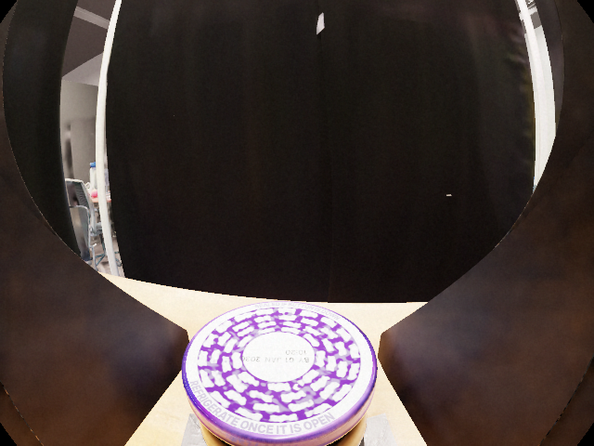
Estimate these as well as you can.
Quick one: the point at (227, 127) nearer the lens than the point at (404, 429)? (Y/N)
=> N
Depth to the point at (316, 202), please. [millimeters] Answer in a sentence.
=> The depth of the point at (316, 202) is 514 mm.
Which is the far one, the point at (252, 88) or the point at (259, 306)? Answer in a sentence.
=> Checking the point at (252, 88) against the point at (259, 306), the farther from the camera turns out to be the point at (252, 88).
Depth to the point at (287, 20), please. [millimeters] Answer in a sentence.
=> Measured from the camera, the point at (287, 20) is 411 mm away.
